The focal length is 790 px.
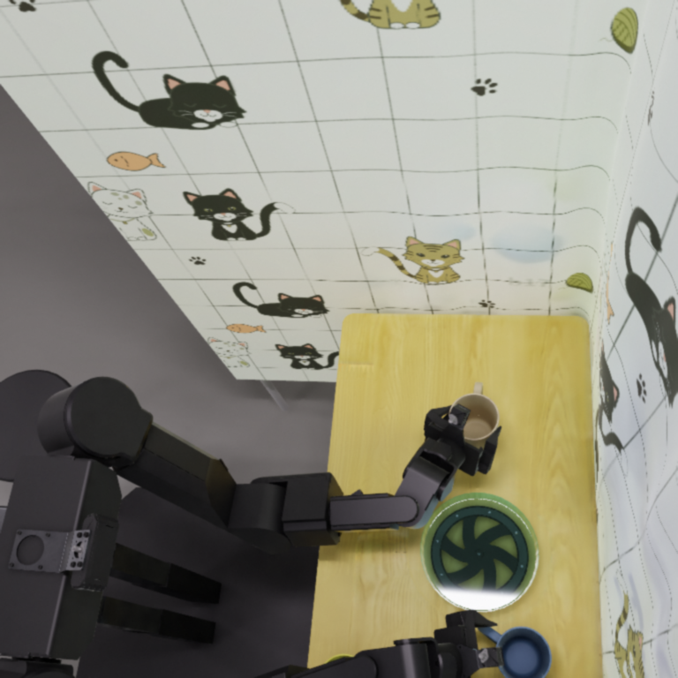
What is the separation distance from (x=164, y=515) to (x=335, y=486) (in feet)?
2.91

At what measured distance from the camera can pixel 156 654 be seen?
1964 millimetres

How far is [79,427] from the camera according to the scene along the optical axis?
1128mm

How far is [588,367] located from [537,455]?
0.21m

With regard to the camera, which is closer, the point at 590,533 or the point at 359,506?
the point at 359,506

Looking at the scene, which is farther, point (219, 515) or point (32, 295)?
point (32, 295)

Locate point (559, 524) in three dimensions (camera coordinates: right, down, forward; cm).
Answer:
(39.9, 33.7, 144.0)

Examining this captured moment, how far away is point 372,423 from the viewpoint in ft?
5.18

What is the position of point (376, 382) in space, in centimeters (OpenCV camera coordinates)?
(7.6, 8.9, 161.2)

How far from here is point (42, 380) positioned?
2074 millimetres

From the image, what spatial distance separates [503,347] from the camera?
1595mm

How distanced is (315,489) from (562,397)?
52.8 cm

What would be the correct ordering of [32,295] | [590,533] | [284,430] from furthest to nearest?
[32,295] → [284,430] → [590,533]

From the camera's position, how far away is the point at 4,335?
272.7 centimetres

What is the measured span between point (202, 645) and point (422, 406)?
0.88 metres

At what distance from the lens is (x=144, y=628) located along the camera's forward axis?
5.164ft

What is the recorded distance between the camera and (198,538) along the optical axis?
6.775 ft
